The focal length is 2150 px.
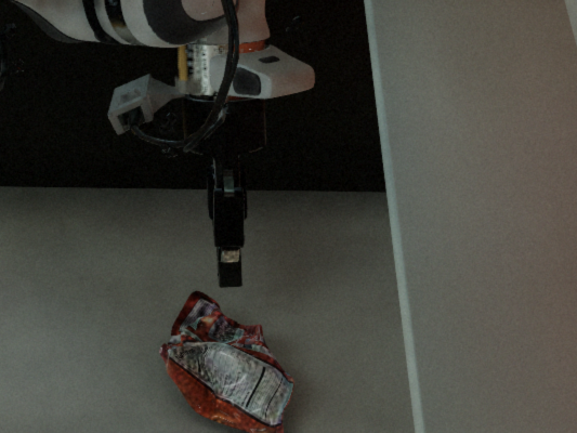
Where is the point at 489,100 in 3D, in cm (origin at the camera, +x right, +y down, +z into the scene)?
(13.6, -7.9, 145.2)

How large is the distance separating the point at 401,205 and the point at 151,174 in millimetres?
893

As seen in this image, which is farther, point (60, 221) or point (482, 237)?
point (60, 221)

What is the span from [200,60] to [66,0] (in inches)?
5.16

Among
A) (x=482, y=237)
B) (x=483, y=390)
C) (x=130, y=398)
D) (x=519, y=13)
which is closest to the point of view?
(x=483, y=390)

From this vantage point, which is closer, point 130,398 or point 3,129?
point 130,398

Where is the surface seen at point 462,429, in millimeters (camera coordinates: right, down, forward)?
(96, 117, 1183)

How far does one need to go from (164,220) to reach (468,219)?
0.873m

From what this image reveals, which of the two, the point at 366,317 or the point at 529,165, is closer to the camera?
the point at 529,165

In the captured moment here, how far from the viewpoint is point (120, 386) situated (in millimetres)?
1971

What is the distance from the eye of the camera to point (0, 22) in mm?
2101

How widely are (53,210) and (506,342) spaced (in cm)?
101.1

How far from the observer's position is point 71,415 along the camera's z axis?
1.938m

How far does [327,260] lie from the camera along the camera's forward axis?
2.138 metres

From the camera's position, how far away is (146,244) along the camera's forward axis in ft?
7.043

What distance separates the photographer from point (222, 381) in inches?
76.07

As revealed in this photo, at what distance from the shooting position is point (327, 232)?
7.137 ft

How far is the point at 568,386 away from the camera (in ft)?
4.001

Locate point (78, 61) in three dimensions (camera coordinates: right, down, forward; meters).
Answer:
(-0.208, -0.154, 2.130)

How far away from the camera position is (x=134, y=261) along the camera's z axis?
2.123 m

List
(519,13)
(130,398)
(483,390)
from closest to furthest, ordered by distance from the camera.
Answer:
(483,390) → (519,13) → (130,398)

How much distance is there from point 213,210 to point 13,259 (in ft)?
0.951

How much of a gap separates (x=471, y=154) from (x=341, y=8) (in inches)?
28.60
